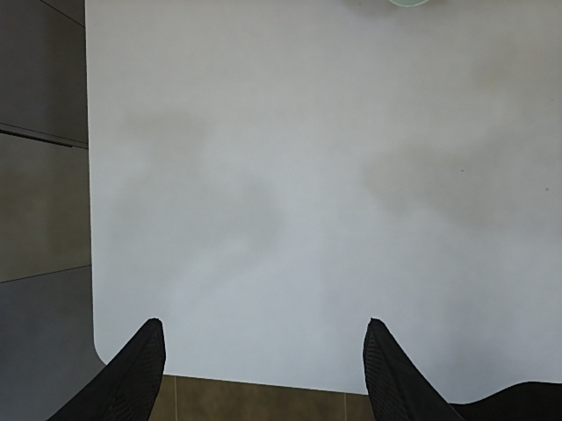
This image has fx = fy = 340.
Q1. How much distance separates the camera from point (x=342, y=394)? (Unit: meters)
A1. Roughly 1.053 m.

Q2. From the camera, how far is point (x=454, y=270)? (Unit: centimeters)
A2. Its depth is about 29.6 cm.

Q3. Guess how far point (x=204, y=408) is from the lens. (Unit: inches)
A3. Estimated at 46.4 in.

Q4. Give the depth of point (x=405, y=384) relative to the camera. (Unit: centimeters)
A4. The depth is 9.9 cm.

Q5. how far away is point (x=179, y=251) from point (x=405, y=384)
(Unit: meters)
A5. It comes to 0.306 m.

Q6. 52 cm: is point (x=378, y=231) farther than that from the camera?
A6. nope

